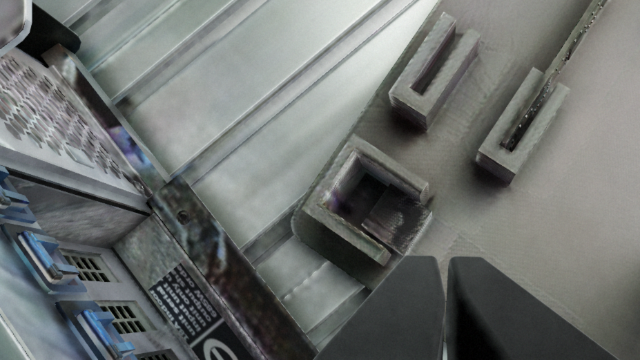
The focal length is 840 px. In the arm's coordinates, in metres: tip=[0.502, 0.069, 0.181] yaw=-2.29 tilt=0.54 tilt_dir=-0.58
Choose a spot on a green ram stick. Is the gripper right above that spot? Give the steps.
Green ram stick: at (588, 17)
Going straight down, the gripper lands at: (440, 300)
Gap right in the picture ≈ 0.050 m
Gap up in the picture ≈ 0.096 m
Picture right, in the arm's axes = (cos(yaw), sin(yaw)) = (cos(-2.29), sin(-2.29)) = (-0.659, -0.752)
Picture up, in the arm's axes = (-sin(yaw), cos(yaw)) = (0.752, -0.659)
Move = gap right · picture right + gap up · picture up = 0.050 · (-0.659, -0.752) + 0.096 · (0.752, -0.659) = (0.039, -0.101) m
Target = tip + move = (0.502, 0.069) + (0.039, -0.101) = (0.541, -0.032) m
Distance to move = √(0.039² + (-0.101)²) = 0.108 m
Lined up (within 0.02 m)? 0.108 ≥ 0.02, so no
